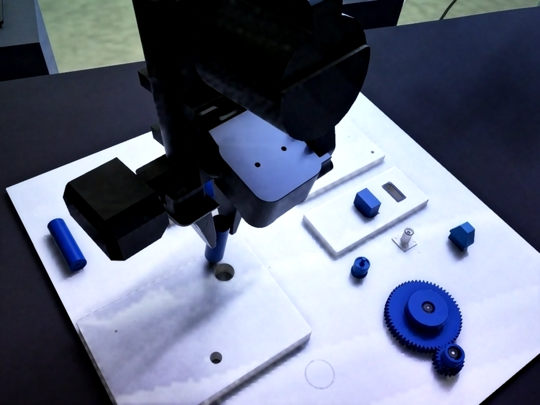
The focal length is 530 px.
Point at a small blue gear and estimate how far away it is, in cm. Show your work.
Location: (447, 368)
Endpoints: (436, 371), (461, 347)
Size in the image = √((461 − 436)² + (371 − 347)²) = 35 px
Physical size ≈ 2.7 cm
Depth = focal length × physical size / size in the image = 530 × 2.7 / 35 = 40.9 cm
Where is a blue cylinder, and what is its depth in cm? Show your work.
Location: (72, 260)
Endpoints: (53, 219), (80, 269)
Size in the image = √((80 − 53)² + (269 − 219)²) = 57 px
Physical size ≈ 5.1 cm
Depth = focal length × physical size / size in the image = 530 × 5.1 / 57 = 47.4 cm
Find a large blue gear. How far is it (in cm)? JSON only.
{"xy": [405, 329], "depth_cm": 42.6}
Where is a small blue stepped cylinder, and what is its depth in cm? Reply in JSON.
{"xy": [358, 264], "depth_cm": 45.6}
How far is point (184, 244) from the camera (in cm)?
47.0
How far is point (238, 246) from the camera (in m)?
0.457
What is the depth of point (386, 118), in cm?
59.1
